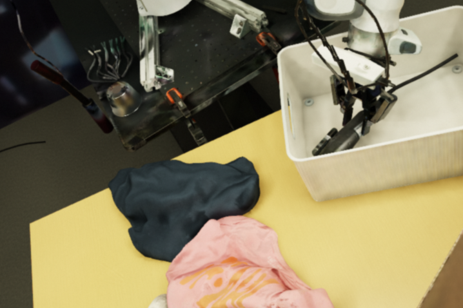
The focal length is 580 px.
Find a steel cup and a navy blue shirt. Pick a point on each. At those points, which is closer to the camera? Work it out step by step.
Steel cup: pixel (117, 96), depth ≈ 136.7 cm
Navy blue shirt: pixel (158, 208), depth ≈ 115.1 cm
Compare the depths: 115.1 < 136.7
Closer: navy blue shirt
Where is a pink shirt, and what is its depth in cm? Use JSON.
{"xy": [222, 260], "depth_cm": 108.5}
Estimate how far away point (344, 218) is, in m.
1.093
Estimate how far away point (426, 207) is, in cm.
105.8
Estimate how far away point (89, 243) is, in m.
1.237
